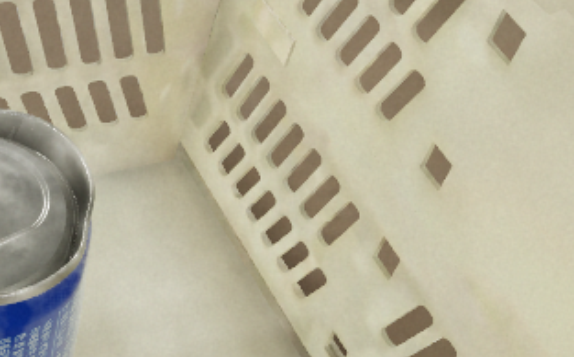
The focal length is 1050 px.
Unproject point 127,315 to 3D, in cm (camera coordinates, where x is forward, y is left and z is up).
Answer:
(34.4, 5.3, -4.5)

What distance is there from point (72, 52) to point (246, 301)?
0.10m

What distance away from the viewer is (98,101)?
1.376 feet

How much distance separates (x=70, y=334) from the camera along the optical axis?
20.8 centimetres

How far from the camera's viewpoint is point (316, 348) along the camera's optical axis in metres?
0.34

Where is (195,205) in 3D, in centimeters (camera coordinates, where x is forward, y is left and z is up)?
(38.5, 3.4, -1.0)

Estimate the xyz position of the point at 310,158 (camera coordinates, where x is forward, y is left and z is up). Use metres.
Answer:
(0.430, -0.010, 0.008)

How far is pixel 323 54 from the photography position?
0.30 metres

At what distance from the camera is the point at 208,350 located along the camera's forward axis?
343 millimetres

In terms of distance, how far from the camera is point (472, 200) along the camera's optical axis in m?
0.26

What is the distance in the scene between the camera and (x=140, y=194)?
0.38 meters

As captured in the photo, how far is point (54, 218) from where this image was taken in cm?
19.9

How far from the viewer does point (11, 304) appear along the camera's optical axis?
0.598 feet
